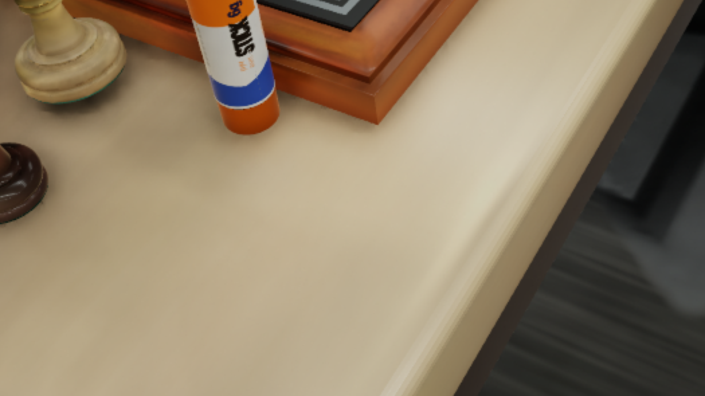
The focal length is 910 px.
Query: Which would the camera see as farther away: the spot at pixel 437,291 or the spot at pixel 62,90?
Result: The spot at pixel 62,90, it's more distant.
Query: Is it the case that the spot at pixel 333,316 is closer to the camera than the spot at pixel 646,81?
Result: yes
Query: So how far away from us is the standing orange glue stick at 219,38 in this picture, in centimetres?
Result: Close to 26.6 cm.
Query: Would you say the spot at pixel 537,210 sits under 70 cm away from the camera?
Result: yes
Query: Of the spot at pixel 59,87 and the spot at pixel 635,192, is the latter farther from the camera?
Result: yes
